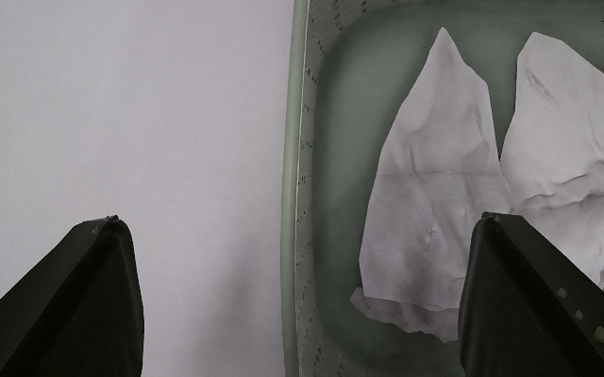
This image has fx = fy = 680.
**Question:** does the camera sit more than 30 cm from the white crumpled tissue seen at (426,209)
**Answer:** no

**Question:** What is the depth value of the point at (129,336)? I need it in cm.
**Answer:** 8.7 cm

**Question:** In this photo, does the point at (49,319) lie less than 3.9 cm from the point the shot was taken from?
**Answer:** no

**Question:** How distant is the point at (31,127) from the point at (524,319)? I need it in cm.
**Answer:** 18.2 cm

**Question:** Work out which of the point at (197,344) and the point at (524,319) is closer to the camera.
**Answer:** the point at (524,319)

